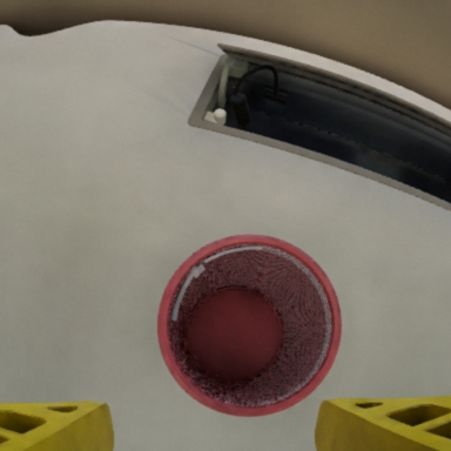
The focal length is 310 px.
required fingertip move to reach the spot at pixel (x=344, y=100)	right: 17.7 centimetres, then up: 19.5 centimetres, then forward: 29.5 centimetres
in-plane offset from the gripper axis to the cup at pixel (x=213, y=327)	right: 0.3 centimetres, then down: 3.8 centimetres
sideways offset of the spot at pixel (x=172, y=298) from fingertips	left: 1.9 centimetres
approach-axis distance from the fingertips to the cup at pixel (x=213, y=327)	16.5 centimetres
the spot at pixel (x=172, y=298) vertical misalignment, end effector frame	up: 1.0 centimetres
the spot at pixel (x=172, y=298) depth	14.7 centimetres
